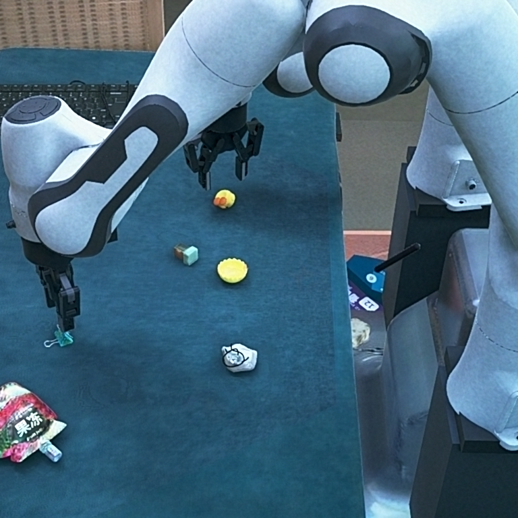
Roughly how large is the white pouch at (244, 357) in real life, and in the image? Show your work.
Real size ≈ 4.8 cm
Edges: (222, 357), (256, 357)
Apparent size = 256 − 222 = 34 px
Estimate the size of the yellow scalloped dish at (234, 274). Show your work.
Real size ≈ 4.4 cm
Edges: (218, 270), (246, 270)
Apparent size = 246 − 218 = 28 px
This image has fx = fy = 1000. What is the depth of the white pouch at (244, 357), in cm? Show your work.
Distance = focal length × real size ÷ apparent size = 1000 × 4.8 ÷ 34 = 141.2 cm
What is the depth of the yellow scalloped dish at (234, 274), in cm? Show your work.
Distance = focal length × real size ÷ apparent size = 1000 × 4.4 ÷ 28 = 157.1 cm
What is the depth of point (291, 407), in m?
1.361
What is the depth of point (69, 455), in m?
1.288
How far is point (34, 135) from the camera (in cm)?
117.4
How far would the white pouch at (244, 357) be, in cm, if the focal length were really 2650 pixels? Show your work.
Distance = focal length × real size ÷ apparent size = 2650 × 4.8 ÷ 34 = 374.1 cm
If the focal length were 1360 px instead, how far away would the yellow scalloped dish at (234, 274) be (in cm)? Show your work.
Distance = focal length × real size ÷ apparent size = 1360 × 4.4 ÷ 28 = 213.7 cm
